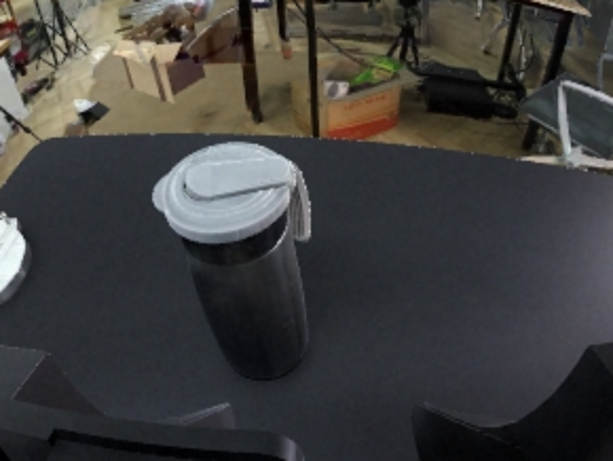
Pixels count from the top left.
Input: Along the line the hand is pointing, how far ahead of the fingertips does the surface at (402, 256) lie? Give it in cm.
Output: 34.2 cm
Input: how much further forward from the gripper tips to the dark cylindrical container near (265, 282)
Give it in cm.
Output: 13.6 cm
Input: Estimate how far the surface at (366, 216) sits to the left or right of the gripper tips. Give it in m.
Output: right by 0.063 m
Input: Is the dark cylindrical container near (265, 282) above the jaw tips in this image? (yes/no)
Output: yes
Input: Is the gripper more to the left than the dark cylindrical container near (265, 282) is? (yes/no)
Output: no
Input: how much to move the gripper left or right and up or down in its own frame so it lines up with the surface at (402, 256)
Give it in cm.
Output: right by 10.5 cm, then down by 11.6 cm
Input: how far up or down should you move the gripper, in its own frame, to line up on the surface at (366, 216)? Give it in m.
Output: down by 0.089 m
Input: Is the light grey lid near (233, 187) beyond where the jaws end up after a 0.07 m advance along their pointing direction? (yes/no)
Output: yes
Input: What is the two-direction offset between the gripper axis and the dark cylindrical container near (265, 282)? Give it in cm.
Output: left by 4.0 cm, then down by 2.4 cm
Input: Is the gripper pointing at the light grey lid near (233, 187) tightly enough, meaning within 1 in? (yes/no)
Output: no
